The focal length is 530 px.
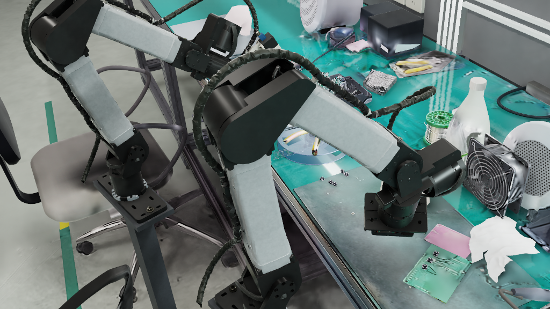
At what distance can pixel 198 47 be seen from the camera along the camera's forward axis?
1049 mm

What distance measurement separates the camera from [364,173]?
1149mm

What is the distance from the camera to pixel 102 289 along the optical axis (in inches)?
80.19

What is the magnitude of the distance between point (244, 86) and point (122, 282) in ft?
5.34

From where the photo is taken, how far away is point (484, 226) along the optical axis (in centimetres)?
98.2

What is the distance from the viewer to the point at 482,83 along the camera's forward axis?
99.6cm

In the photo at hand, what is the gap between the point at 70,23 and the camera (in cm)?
86.1

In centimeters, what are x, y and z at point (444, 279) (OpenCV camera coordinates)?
(28.3, 20.9, 88.9)

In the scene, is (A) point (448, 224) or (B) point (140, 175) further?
(B) point (140, 175)

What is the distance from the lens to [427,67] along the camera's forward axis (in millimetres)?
1525

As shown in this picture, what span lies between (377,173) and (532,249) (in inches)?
15.52

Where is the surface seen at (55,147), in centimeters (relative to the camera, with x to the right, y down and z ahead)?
(-82.5, -2.5, 199.2)

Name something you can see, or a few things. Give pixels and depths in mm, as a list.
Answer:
- square fan (495, 162): 1000 mm
- soldering iron (535, 291): 724 mm
- pink sheet (454, 238): 964 mm
- torn white tissue (485, 233): 958 mm
- flat green circuit board (449, 274): 896 mm

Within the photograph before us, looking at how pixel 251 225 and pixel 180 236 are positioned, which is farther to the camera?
pixel 180 236

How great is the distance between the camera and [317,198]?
1089 millimetres

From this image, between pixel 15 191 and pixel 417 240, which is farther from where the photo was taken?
pixel 15 191

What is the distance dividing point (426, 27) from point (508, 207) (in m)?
0.87

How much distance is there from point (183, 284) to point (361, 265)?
1245 mm
